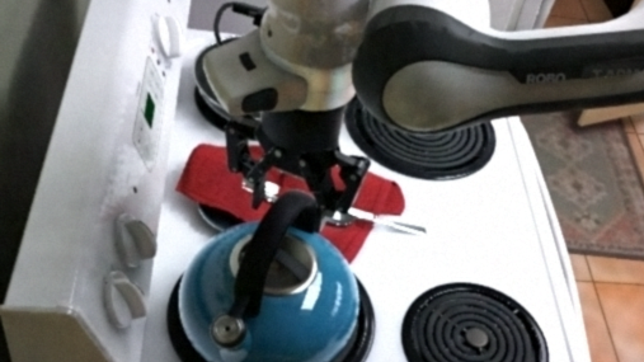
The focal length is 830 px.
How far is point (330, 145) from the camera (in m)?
0.758
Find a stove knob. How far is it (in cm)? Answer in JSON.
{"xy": [173, 48], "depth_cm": 102.1}
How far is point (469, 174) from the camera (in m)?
1.255
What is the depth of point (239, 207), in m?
1.084
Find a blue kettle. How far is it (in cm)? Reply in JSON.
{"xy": [259, 328], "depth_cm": 86.6}
